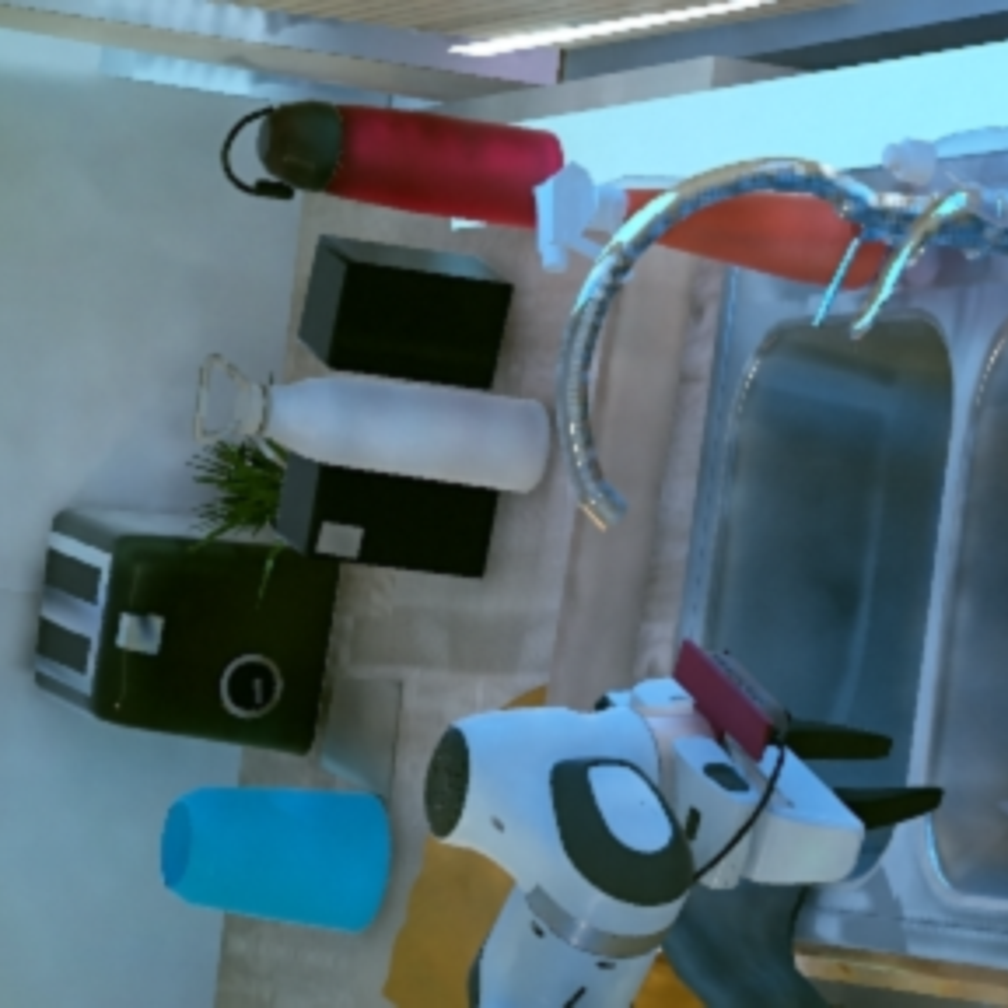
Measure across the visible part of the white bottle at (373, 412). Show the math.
True size ≈ 6.8 cm
Opposite edges: (366, 468), (378, 381)
Size in pixels = √((378 - 366)² + (468 - 381)²) = 88 px
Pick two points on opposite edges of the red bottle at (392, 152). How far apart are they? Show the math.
True size ≈ 7.6 cm
Opposite edges: (386, 205), (398, 108)
Size in pixels = √((398 - 386)² + (205 - 108)²) = 98 px
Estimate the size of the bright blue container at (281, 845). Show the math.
True size ≈ 18.8 cm
Opposite edges: (161, 851), (388, 863)
Size in pixels = √((388 - 161)² + (863 - 851)²) = 227 px
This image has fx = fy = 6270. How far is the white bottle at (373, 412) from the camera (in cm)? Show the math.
Depth = focal length × true size / size in pixels = 6270 × 6.8 / 88 = 484.5 cm
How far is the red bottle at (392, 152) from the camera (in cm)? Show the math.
Depth = focal length × true size / size in pixels = 6270 × 7.6 / 98 = 486.2 cm
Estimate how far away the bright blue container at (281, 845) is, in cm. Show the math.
Depth = focal length × true size / size in pixels = 6270 × 18.8 / 227 = 519.3 cm
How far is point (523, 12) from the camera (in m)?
4.916
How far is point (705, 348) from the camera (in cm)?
464.4
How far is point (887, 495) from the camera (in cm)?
459.1
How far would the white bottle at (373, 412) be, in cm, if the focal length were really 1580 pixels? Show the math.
Depth = focal length × true size / size in pixels = 1580 × 6.8 / 88 = 122.1 cm
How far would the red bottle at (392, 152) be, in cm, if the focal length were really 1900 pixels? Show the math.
Depth = focal length × true size / size in pixels = 1900 × 7.6 / 98 = 147.3 cm
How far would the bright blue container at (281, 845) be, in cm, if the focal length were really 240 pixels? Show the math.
Depth = focal length × true size / size in pixels = 240 × 18.8 / 227 = 19.9 cm
